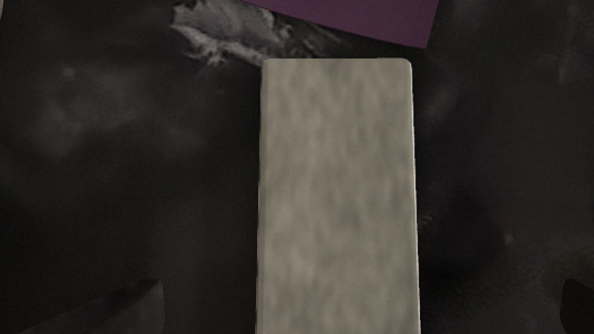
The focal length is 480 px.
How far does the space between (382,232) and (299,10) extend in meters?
0.088

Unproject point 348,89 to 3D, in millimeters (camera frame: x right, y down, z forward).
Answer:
(17, -26, 161)

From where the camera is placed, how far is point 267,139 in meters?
0.160

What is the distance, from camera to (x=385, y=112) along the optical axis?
16.0 centimetres

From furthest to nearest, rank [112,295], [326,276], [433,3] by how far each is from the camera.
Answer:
1. [433,3]
2. [326,276]
3. [112,295]

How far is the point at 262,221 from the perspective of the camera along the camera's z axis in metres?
0.155

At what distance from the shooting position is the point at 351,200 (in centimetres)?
15.5

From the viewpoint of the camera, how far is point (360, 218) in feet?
0.506

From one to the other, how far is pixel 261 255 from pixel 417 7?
10.7cm

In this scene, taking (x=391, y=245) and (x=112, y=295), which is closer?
(x=112, y=295)

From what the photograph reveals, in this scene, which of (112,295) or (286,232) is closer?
(112,295)

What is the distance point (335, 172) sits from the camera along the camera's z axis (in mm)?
157

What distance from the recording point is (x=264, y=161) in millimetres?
159

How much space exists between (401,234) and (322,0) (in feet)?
0.302

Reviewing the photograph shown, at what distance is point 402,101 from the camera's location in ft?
0.525

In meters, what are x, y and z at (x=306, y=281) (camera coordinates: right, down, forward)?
(0.003, 0.036, 0.152)

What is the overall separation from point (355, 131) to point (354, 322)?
6.1cm

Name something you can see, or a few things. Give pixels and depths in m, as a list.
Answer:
- grey sanding block [335, 210]: 0.155 m
